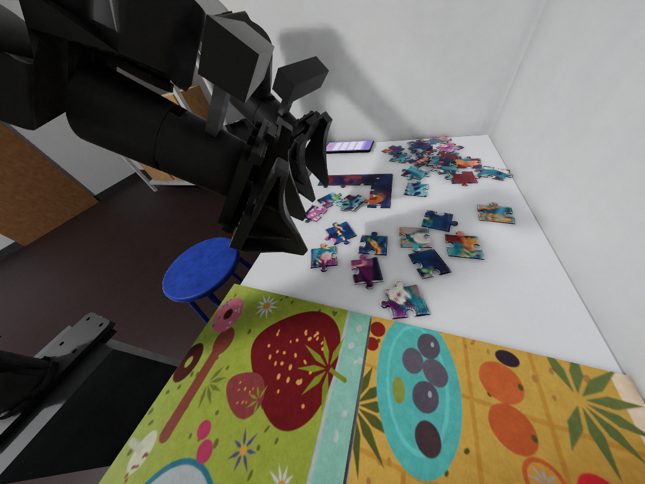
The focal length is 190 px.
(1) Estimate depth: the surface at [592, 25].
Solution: Around 25.1cm.
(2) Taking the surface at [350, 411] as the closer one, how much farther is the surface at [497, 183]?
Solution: Around 18.9cm.
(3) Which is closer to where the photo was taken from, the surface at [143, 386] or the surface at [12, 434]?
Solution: The surface at [12, 434].
